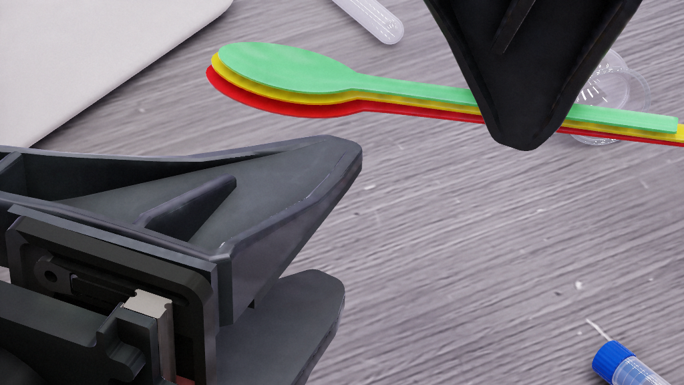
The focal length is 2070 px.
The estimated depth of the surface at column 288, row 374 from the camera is fifty-three centimetres.
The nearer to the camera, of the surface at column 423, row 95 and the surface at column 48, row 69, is the surface at column 423, row 95.
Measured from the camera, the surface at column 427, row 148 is eighty centimetres away.
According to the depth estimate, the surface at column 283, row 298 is fifty-five centimetres from the camera.
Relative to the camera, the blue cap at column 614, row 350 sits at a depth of seventy centimetres.
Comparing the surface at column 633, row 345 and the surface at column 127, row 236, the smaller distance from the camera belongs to the surface at column 127, row 236.
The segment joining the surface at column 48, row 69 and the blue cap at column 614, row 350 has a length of twenty-four centimetres.
